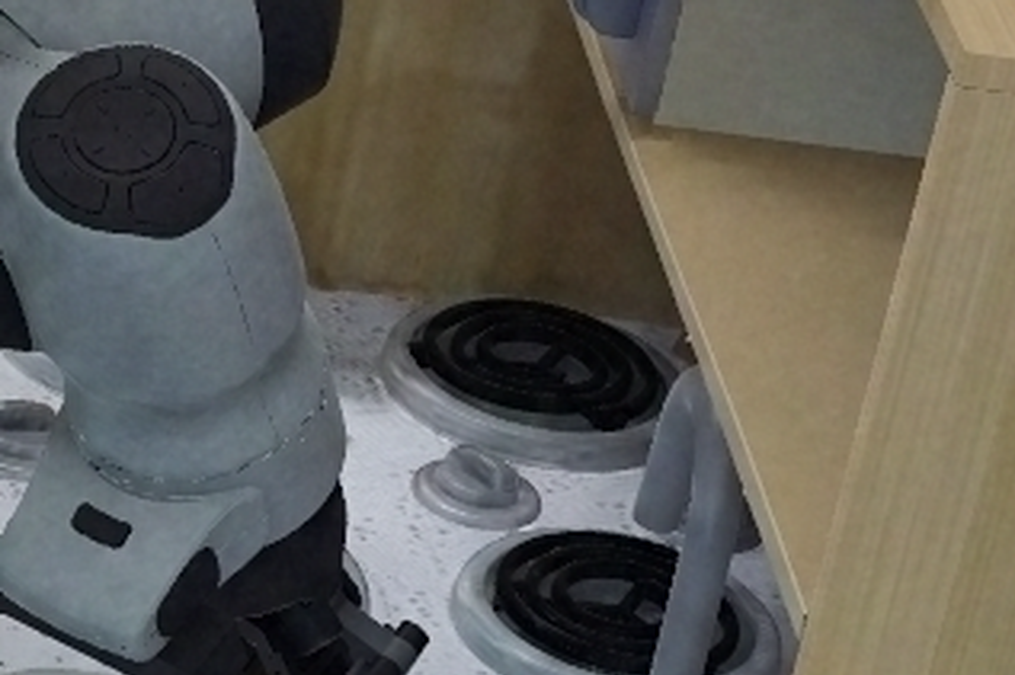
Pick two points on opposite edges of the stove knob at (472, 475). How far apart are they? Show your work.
Real size ~ 3.6 cm
Opposite edges: (441, 460), (518, 498)
Size in pixels = sqrt((518 - 441)**2 + (498 - 460)**2) = 86 px
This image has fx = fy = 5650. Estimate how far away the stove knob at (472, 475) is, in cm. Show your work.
Depth = focal length * real size / size in pixels = 5650 * 3.6 / 86 = 236.5 cm
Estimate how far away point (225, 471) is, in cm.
185.4
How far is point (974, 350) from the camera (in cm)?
177.2
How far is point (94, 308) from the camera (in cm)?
178.3
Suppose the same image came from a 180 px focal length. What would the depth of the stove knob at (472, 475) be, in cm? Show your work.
Depth = focal length * real size / size in pixels = 180 * 3.6 / 86 = 7.5 cm
